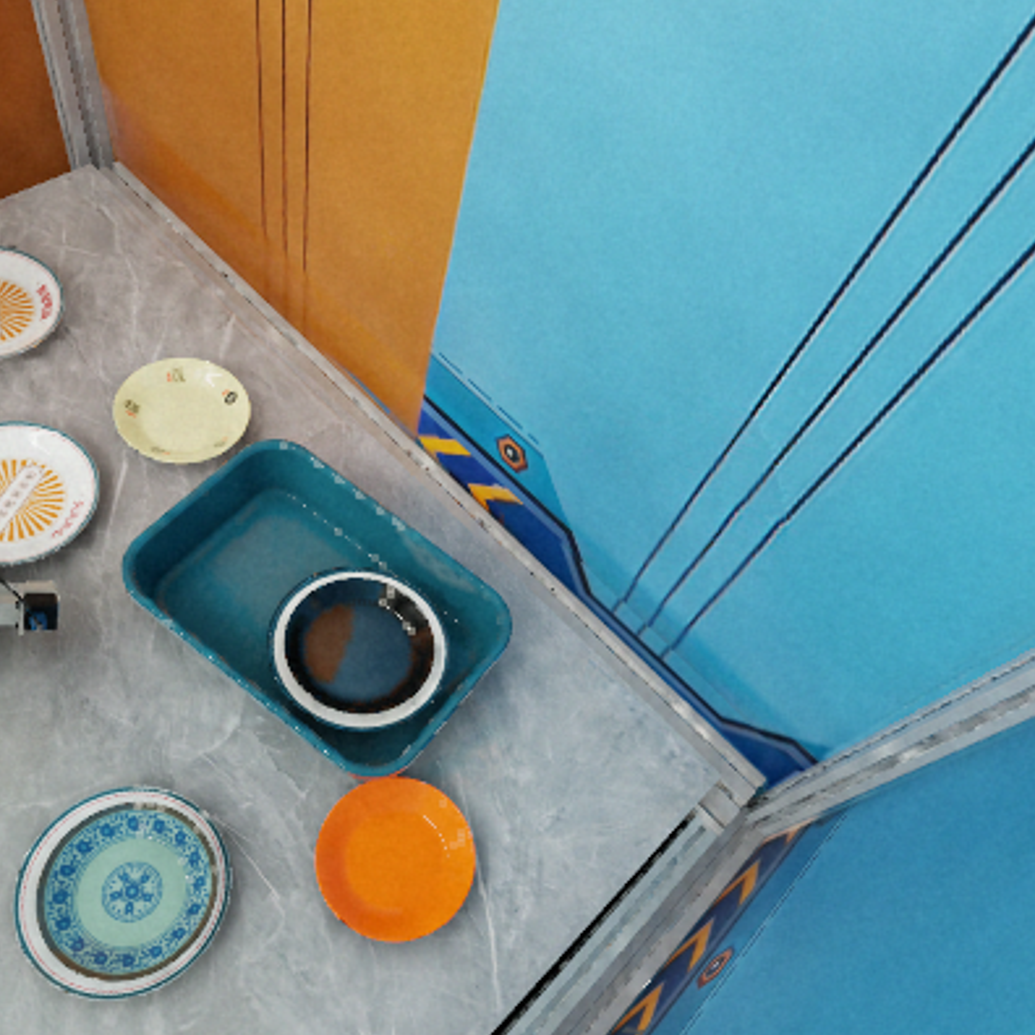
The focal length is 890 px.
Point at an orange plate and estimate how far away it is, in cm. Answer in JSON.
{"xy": [385, 840], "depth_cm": 84.1}
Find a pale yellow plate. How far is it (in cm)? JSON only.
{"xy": [155, 398], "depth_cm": 102.4}
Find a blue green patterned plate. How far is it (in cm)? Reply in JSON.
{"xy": [134, 908], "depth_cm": 76.9}
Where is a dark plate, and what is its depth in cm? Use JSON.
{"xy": [341, 623], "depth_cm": 89.8}
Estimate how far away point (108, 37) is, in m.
1.05
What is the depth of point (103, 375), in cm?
103.4
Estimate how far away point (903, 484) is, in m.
0.62
